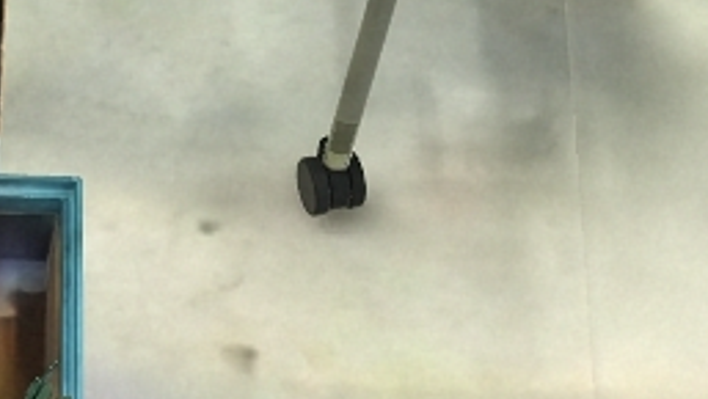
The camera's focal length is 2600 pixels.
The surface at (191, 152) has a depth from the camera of 2.44 m.
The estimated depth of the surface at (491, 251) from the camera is 2.42 m.
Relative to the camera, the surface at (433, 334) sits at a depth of 2.35 m.
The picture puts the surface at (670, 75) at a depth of 2.59 m.
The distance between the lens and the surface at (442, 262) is 2.40 m.
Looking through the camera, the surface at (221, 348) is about 2.31 m away.
